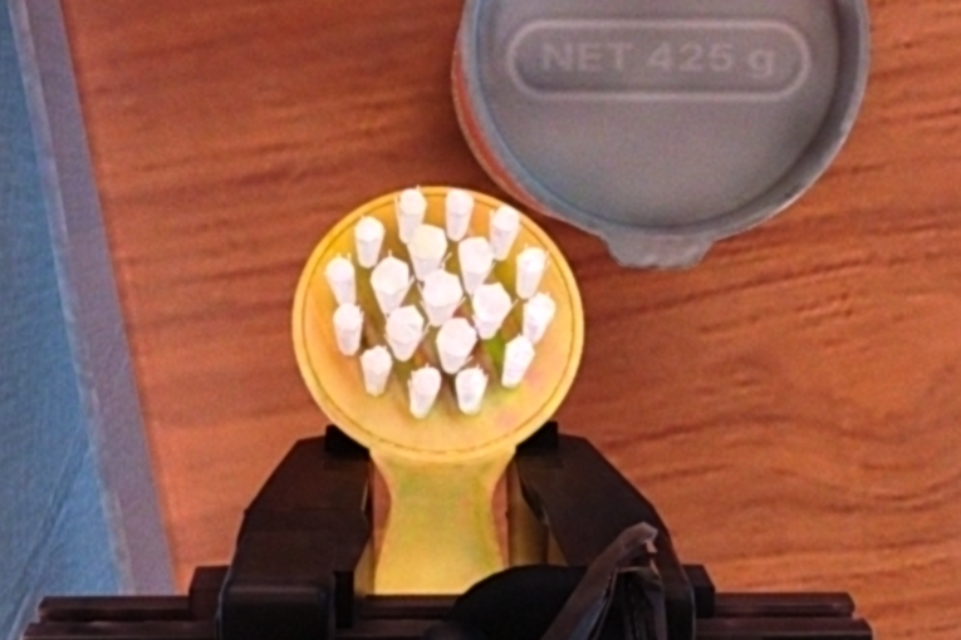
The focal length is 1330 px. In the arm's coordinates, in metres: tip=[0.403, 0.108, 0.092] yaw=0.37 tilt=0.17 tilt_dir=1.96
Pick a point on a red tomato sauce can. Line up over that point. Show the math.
Red tomato sauce can: at (660, 134)
Spot straight below the gripper: (432, 393)
Offset right in the picture ≈ 0.037 m
Offset up in the picture ≈ 0.056 m
Picture right, in the arm's axes = (cos(yaw), sin(yaw)) = (cos(0.37), sin(0.37)) = (0.932, 0.362)
Picture up, in the arm's axes = (-sin(yaw), cos(yaw)) = (-0.362, 0.932)
Move = offset right · picture right + offset up · picture up = 0.037 · (0.932, 0.362) + 0.056 · (-0.362, 0.932) = (0.014, 0.066) m
Goal = tip + move = (0.403, 0.108) + (0.014, 0.066) = (0.417, 0.174) m
Length of the move = √(0.014² + 0.066²) = 0.067 m
Lined up already (within 0.02 m)? 0.067 ≥ 0.02, so no
